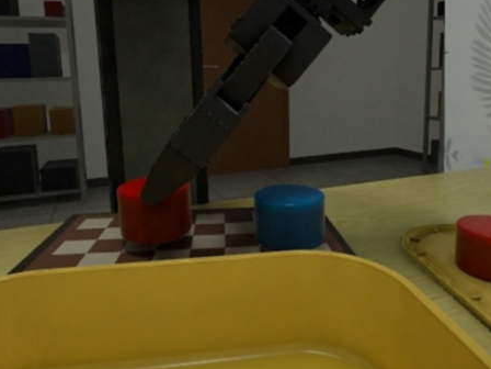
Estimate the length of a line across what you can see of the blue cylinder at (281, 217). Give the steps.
Actual size ≈ 5.2 cm
Edge pixels: (254, 217), (324, 217)
Size in pixels = 324 - 254 = 70 px
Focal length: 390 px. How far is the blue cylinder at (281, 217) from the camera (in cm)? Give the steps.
Depth = focal length · actual size / size in pixels = 390 · 5.2 / 70 = 29.0 cm
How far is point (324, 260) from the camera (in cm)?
23.2
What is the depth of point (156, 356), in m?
0.227
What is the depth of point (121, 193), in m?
0.284
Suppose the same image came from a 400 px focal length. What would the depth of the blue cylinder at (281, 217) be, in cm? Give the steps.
Depth = focal length · actual size / size in pixels = 400 · 5.2 / 70 = 29.7 cm
